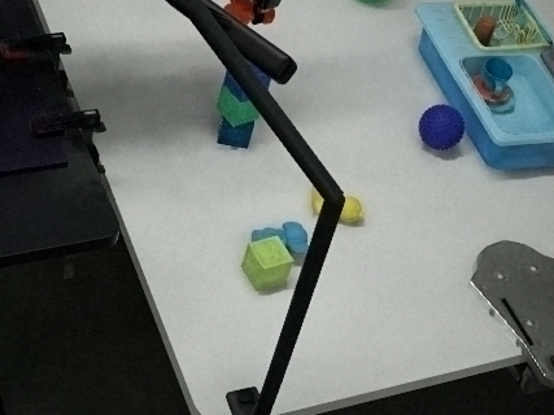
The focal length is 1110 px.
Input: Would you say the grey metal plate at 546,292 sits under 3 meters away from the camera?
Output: yep
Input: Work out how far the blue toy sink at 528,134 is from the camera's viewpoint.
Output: roughly 1.98 meters
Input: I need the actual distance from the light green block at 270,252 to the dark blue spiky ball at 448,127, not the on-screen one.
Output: roughly 0.47 meters
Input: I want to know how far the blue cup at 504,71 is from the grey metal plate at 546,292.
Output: roughly 0.48 meters
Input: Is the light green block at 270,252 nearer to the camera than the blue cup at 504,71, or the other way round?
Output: the light green block
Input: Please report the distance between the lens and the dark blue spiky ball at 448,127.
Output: roughly 1.98 meters
